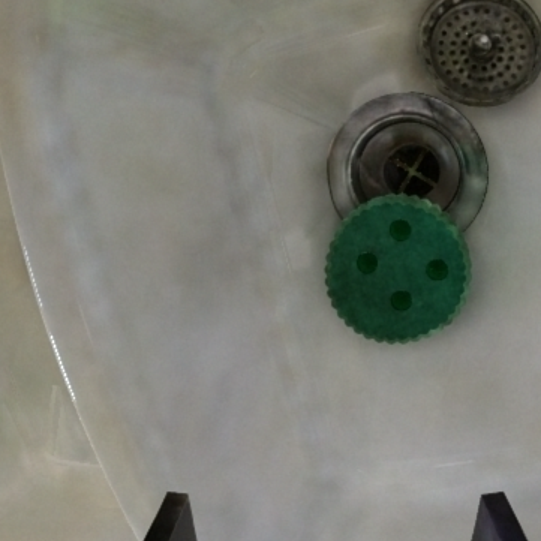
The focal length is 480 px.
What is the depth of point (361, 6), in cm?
30.6
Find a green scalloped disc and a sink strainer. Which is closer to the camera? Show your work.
Green scalloped disc: at (403, 295), depth: about 34.6 cm
Sink strainer: at (478, 45), depth: about 27.5 cm
Comparison: 27.5 < 34.6
Answer: sink strainer
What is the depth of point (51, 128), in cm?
20.1
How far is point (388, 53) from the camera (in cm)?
31.9
